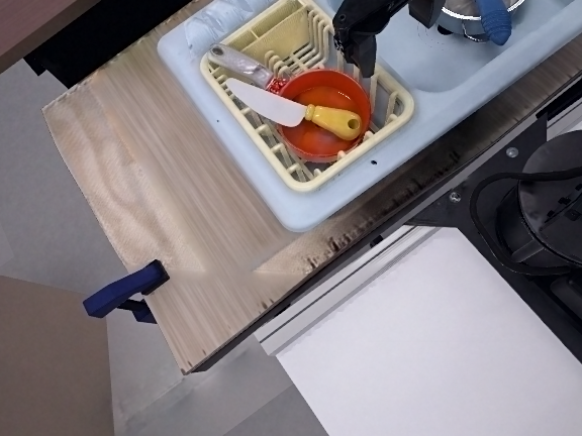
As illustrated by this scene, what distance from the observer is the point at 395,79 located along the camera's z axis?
1.231ft

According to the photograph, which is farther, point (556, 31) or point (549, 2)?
point (549, 2)

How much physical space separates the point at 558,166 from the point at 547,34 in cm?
14.5

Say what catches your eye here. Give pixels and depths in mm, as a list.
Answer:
- blue fork [489,12]: 391 mm
- yellow-handled knife [317,114]: 390 mm
- pale yellow dish rack [394,85]: 364 mm

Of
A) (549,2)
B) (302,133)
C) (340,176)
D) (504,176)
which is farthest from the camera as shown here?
(549,2)

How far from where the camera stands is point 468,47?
1.444ft

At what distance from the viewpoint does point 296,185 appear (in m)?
0.352

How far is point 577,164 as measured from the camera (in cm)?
29.1

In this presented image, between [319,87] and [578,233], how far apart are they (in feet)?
0.866

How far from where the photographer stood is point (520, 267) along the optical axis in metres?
0.288

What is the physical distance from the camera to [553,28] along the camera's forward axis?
36.5 centimetres

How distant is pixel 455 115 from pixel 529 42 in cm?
9.3

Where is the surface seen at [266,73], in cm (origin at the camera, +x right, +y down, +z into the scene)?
(-2.4, -13.8, 39.3)

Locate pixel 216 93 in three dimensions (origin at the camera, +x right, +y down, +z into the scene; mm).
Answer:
(-71, -120, 396)

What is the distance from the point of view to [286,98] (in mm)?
409

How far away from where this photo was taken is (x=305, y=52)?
0.465m

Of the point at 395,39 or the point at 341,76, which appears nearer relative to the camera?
the point at 341,76

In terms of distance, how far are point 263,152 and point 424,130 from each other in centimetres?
14.0
